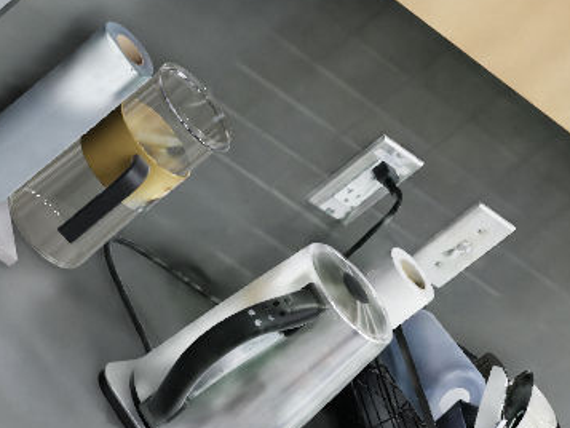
What's the depth to the black cable at column 142, row 336, in m?
about 3.14 m
What's the depth to the spot at column 478, row 251, in m?
about 3.41 m
What's the depth to the silver electric kettle at column 289, row 337, in m?
about 2.94 m
What's the depth to the spot at column 102, row 82, in m?
about 2.98 m
What's the depth to the spot at column 527, row 289, in m?
about 3.48 m
What's the depth to the spot at column 77, row 24, in m?
about 3.04 m
